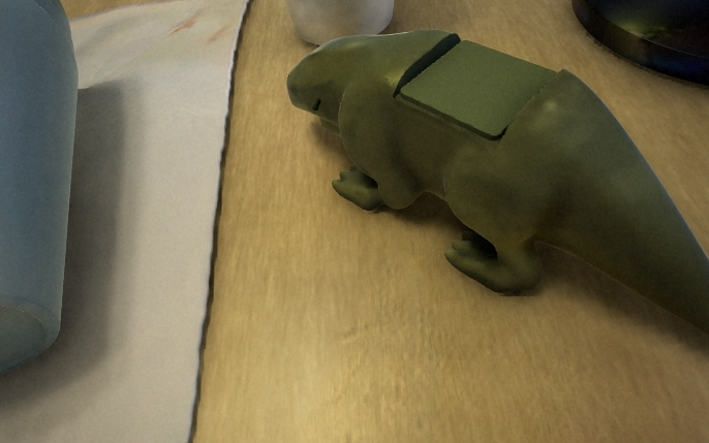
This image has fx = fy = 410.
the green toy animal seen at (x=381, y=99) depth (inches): 4.6
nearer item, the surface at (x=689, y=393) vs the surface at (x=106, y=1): surface at (x=689, y=393)
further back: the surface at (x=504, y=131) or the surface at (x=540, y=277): surface at (x=540, y=277)
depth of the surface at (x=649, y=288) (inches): 4.1
